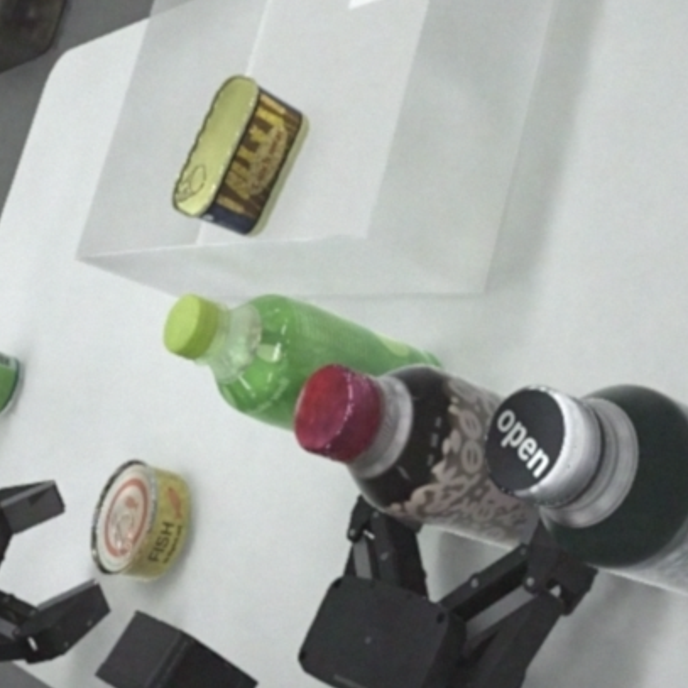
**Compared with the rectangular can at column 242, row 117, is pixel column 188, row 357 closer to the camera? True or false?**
true

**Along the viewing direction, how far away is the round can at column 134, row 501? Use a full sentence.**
The camera depth at the round can at column 134, row 501 is 75.8 centimetres.

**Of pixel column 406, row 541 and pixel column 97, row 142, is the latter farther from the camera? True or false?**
true

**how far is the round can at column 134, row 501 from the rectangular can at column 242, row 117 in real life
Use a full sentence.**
The straight-line distance between the rectangular can at column 242, row 117 and the round can at column 134, row 501 is 26.7 centimetres.

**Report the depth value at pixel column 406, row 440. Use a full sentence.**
In camera coordinates, pixel column 406, row 440 has a depth of 45.2 centimetres.

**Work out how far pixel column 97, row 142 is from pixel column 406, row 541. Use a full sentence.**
In the real scene, pixel column 97, row 142 and pixel column 406, row 541 are separated by 66.9 centimetres, point to point.

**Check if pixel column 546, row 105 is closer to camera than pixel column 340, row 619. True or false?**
false

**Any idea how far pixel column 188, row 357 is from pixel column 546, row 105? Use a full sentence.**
From pixel column 188, row 357 to pixel column 546, row 105 it is 24.2 centimetres.

